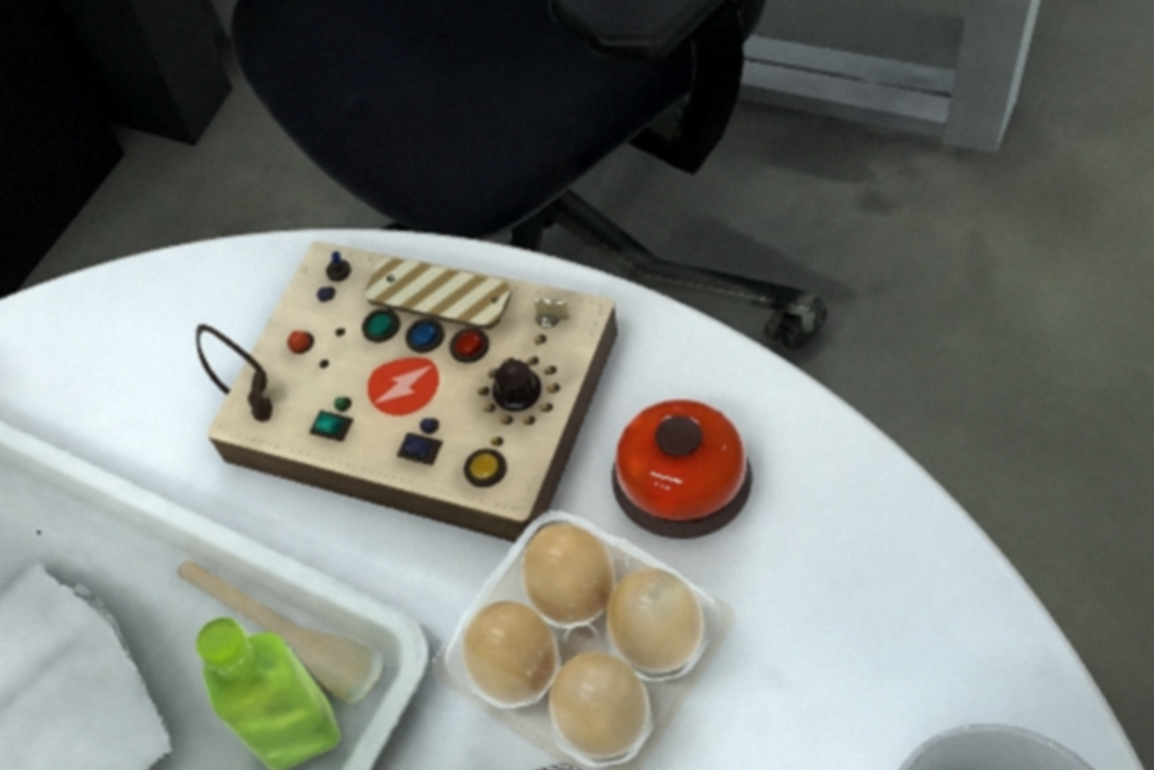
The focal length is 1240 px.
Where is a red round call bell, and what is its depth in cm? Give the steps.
Location: (699, 465)
Opposite edges: (682, 400), (682, 538)
Span in pixels = 538 − 400 = 138 px
Actual span ≈ 7.0 cm
Distance from the camera = focal length × actual span / span in pixels = 1240 × 7.0 / 138 = 62.9 cm
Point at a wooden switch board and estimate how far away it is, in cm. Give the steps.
Location: (466, 365)
Opposite edges: (260, 337), (581, 426)
Span in pixels = √((581 − 260)² + (426 − 337)²) = 333 px
Actual span ≈ 19.7 cm
Distance from the camera = focal length × actual span / span in pixels = 1240 × 19.7 / 333 = 73.4 cm
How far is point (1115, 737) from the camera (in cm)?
54.0
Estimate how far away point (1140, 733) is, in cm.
121.0
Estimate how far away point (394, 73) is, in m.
1.258
